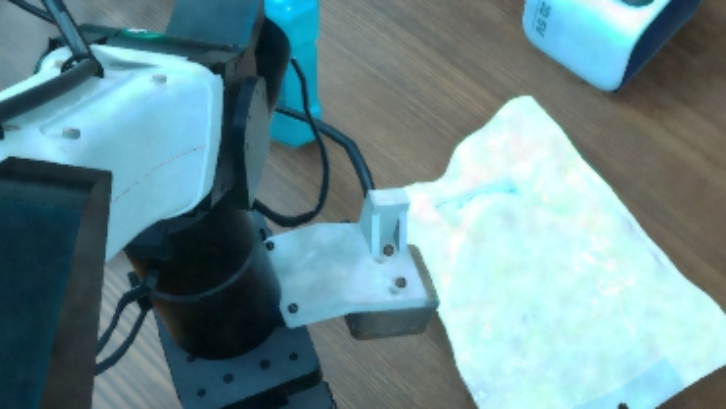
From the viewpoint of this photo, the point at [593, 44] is 102.5 cm away.
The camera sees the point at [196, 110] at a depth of 54.4 cm.
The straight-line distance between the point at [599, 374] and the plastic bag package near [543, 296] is 5.8 cm.
